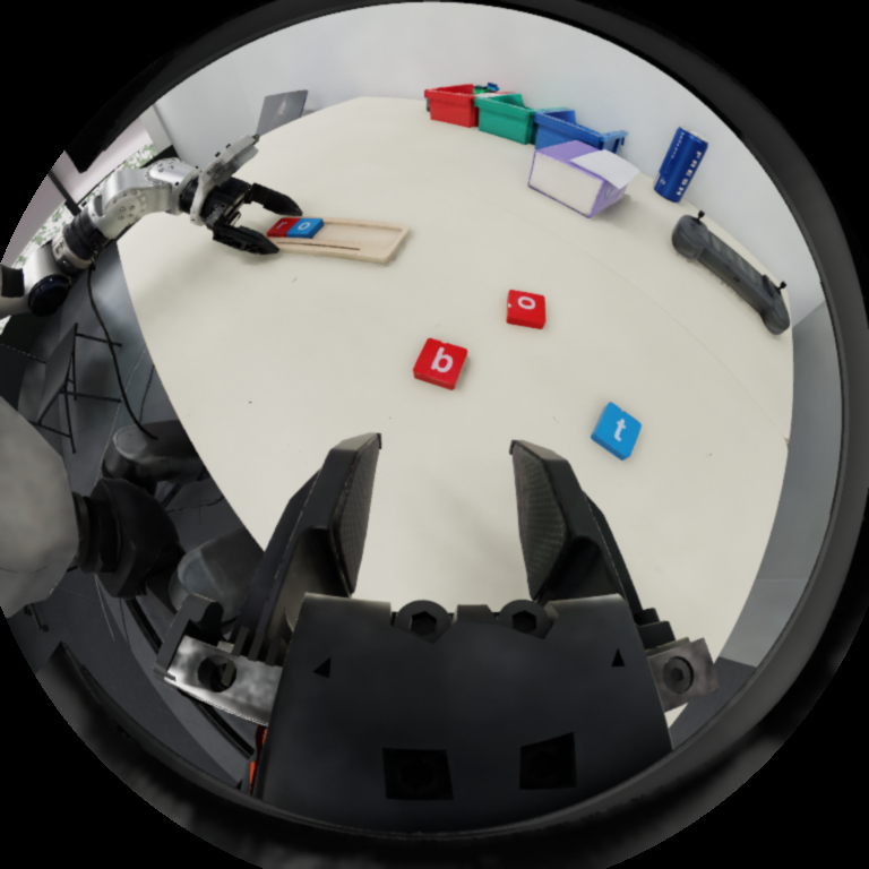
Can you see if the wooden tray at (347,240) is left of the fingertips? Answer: Yep
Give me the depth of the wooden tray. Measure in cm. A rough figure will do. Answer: Close to 28cm.
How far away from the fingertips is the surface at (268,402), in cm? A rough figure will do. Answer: 18cm in a straight line.
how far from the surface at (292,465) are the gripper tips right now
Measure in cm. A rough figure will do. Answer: The gap is 15cm.
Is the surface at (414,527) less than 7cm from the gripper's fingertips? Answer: Nope
